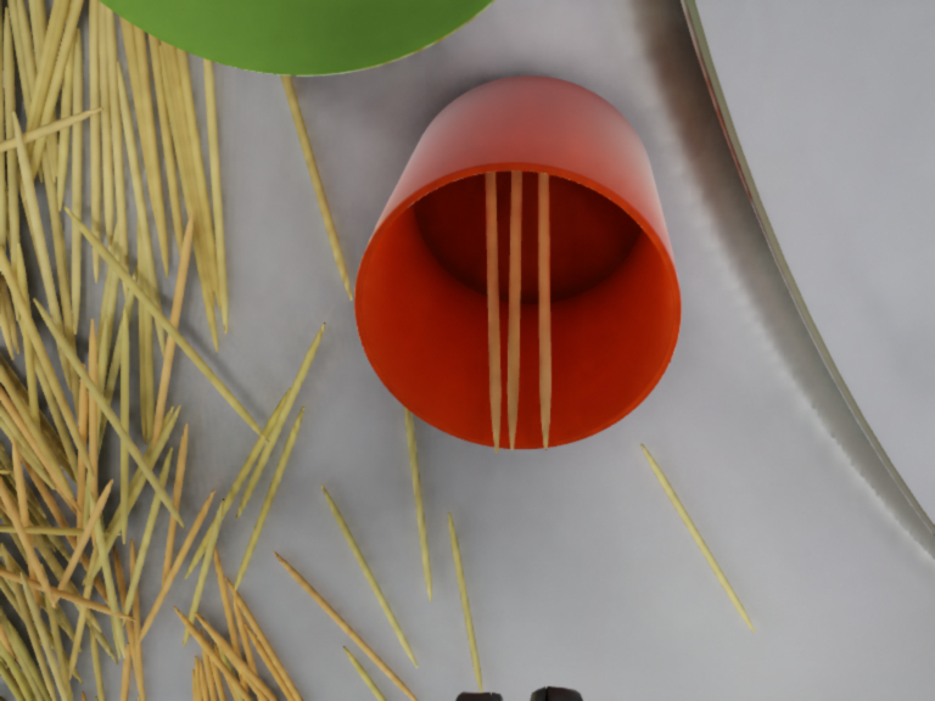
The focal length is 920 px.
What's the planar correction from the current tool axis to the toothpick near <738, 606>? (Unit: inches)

right by 2.0 in, then down by 2.9 in

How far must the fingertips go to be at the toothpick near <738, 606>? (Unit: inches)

around 4.9 in

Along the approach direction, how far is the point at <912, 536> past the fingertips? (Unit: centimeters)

around 8.9 cm

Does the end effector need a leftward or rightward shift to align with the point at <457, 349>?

left

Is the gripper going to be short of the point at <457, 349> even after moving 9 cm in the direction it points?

no

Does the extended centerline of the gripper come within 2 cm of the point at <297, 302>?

no

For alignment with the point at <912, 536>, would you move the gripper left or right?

right

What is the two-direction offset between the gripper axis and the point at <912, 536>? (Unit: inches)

right by 3.3 in, then down by 2.0 in

